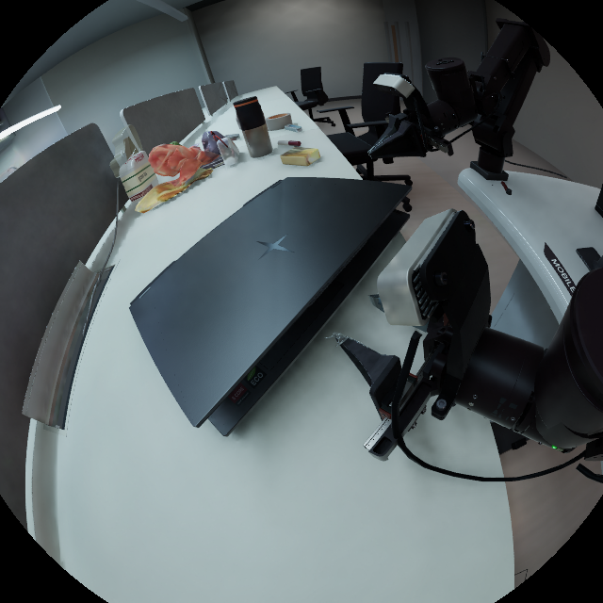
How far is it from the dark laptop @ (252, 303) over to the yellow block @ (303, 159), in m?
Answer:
0.428
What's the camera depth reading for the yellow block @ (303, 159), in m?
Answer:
0.495
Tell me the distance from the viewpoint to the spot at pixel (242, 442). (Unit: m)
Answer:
0.200
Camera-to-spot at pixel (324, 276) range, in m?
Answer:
0.213
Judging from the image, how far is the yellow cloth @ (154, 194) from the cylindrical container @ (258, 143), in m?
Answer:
0.321
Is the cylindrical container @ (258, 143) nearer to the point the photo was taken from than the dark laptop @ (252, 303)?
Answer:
No
